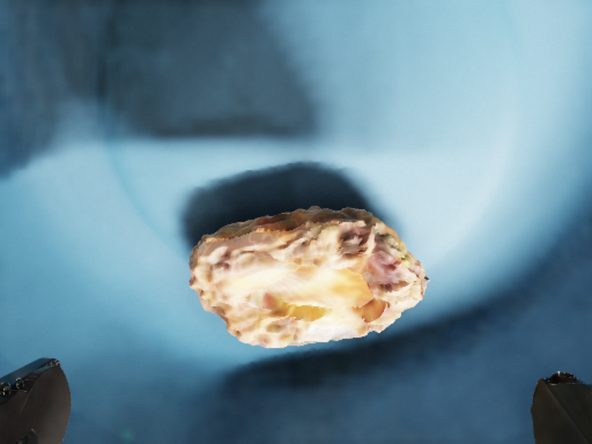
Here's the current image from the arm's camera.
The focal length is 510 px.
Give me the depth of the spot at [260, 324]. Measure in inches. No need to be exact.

6

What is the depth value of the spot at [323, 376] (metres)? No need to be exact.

0.17

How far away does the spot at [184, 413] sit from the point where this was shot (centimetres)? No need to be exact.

15

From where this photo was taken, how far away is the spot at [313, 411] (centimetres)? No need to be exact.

16

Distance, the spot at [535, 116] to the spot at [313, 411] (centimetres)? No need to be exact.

11

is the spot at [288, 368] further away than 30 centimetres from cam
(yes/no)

no

